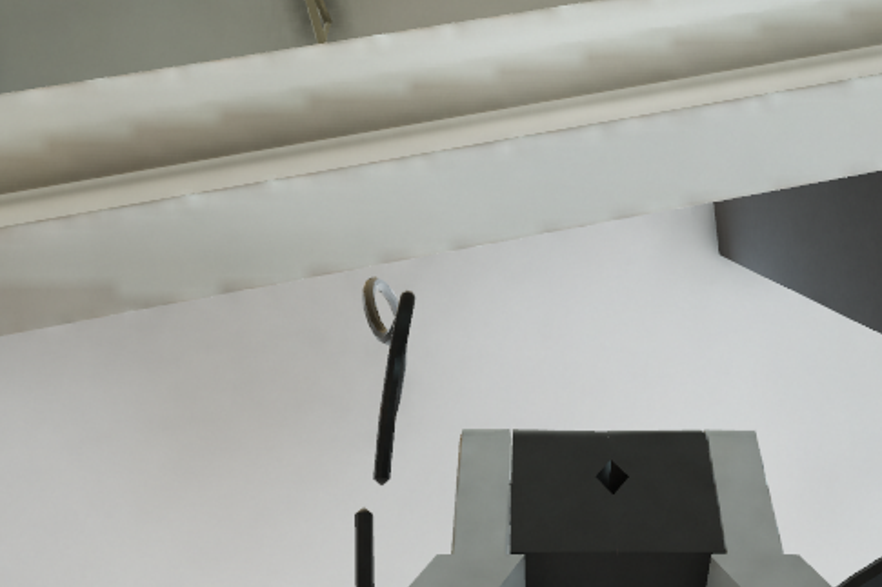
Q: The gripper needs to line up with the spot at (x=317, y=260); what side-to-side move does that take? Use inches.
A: Roughly 1.4 in to the left for the spot at (x=317, y=260).
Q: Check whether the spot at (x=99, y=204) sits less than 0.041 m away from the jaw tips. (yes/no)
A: no
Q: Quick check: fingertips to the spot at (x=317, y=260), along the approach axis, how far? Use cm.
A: Around 3.2 cm forward.
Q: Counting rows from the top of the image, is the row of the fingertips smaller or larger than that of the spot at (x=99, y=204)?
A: The row number is larger for the fingertips.
